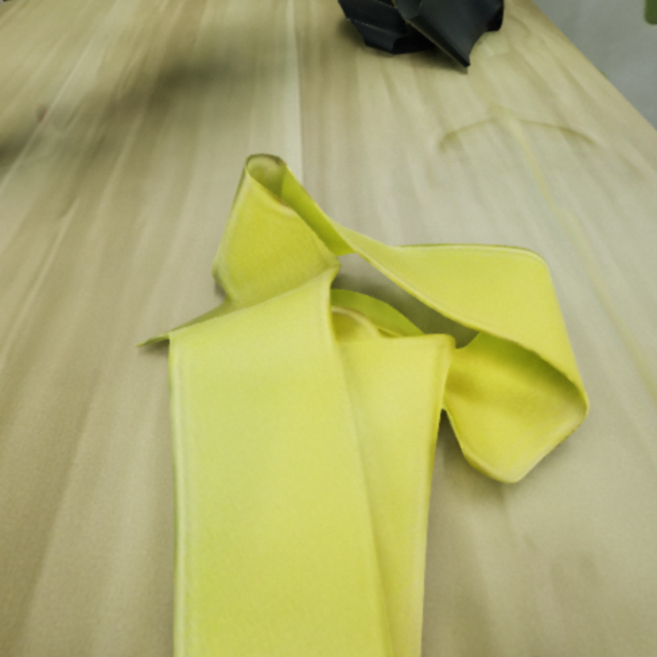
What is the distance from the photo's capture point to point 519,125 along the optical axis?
0.31 m

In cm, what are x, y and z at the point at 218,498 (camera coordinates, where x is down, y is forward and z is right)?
(4.6, 12.9, -3.0)

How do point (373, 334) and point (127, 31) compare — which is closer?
point (373, 334)

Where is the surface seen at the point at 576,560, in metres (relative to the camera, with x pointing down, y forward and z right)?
(0.067, 0.143, 0.070)

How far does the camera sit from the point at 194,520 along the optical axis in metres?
0.13

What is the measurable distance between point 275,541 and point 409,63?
36.1 centimetres

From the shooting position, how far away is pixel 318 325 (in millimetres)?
161

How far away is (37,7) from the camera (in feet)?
1.57

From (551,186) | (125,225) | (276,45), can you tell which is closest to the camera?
(125,225)

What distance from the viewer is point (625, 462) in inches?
6.46

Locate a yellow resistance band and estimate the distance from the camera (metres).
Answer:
(323,521), 0.122 metres

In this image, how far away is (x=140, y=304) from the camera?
209 mm

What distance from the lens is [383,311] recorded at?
0.666 ft

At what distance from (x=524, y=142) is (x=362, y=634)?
280 mm

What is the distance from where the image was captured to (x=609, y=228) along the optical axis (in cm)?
24.6

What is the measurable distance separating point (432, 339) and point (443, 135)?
189mm

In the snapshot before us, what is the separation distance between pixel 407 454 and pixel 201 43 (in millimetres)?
394

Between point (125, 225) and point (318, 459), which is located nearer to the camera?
point (318, 459)
